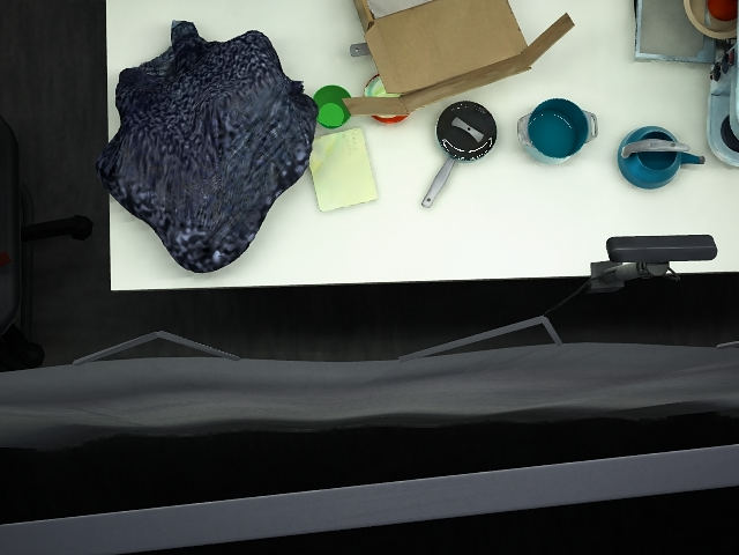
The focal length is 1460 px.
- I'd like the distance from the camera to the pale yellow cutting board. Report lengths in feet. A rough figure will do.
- I'd estimate 9 feet.
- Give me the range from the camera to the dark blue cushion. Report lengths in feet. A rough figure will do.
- Approximately 8 feet.
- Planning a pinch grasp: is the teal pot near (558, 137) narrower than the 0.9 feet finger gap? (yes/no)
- yes
